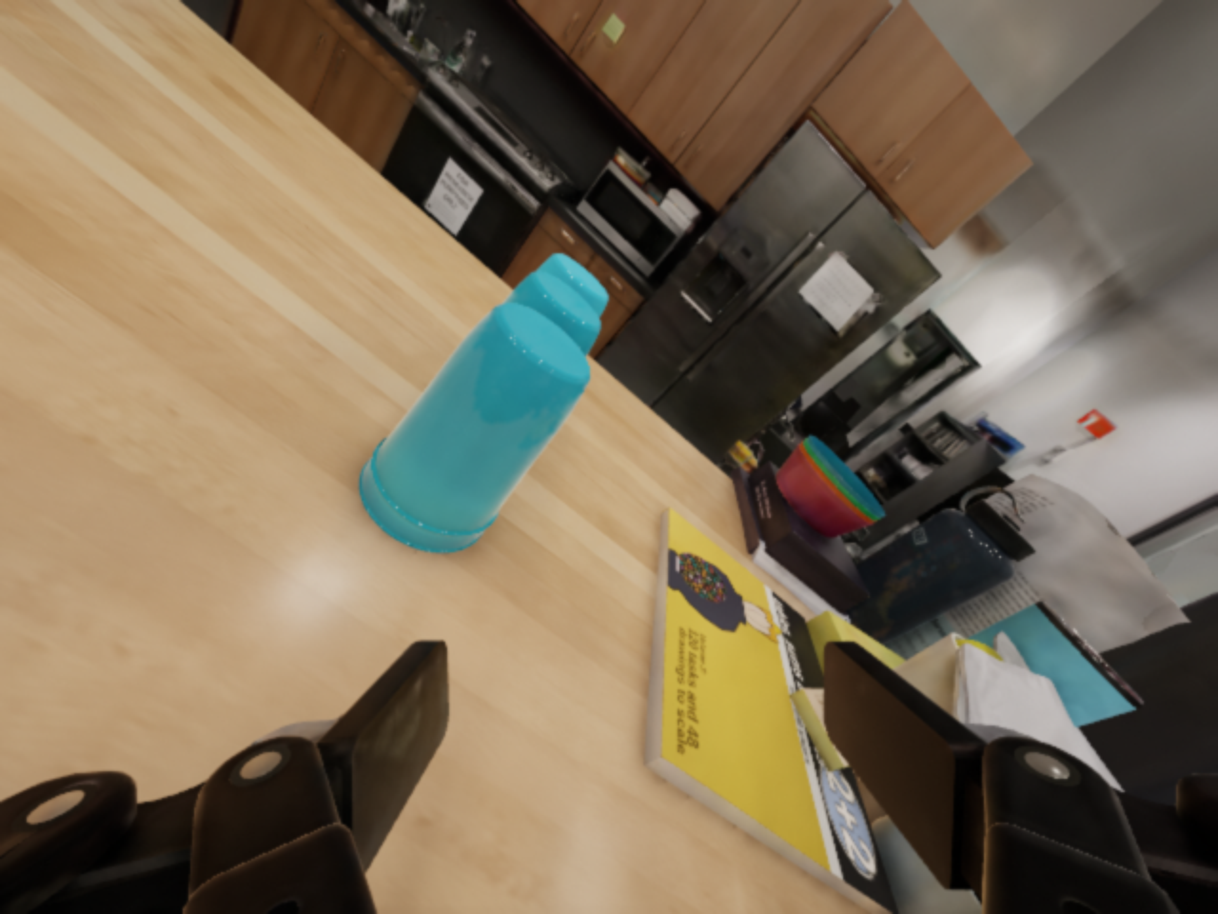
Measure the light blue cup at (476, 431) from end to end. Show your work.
Real span: about 13.0 cm
Edge pixels: (392, 536), (560, 327)
Span in the image = sqrt((560 - 392)^2 + (536 - 327)^2) = 268 px
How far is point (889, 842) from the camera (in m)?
0.29
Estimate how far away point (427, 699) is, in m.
0.09
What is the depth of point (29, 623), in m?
0.13
